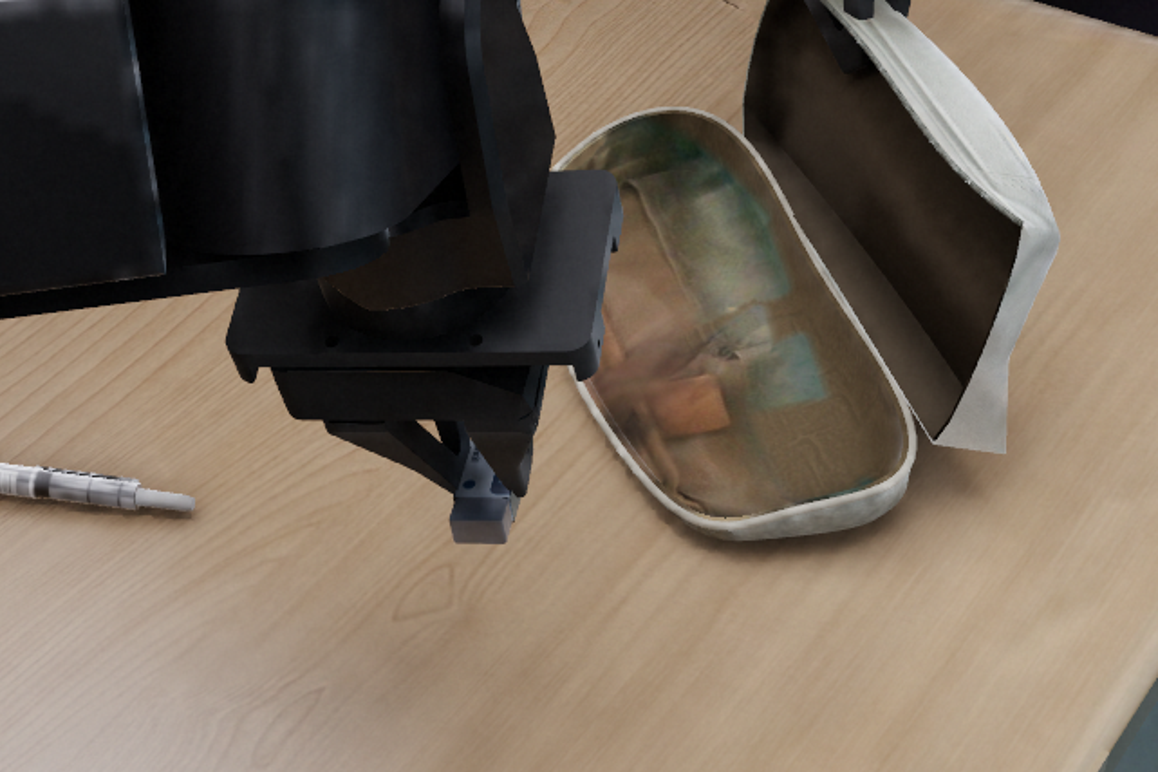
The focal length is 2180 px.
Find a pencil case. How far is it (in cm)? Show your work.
Pixel: (830, 275)
Opposite edges: (608, 438), (1010, 132)
Size in pixels = sqrt((1010 - 608)^2 + (438 - 132)^2) = 505 px
Real size ≈ 17.3 cm
Depth = focal length * real size / size in pixels = 2180 * 17.3 / 505 = 74.7 cm
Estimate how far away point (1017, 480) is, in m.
0.760
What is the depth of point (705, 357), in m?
0.800
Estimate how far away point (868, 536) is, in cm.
74.1
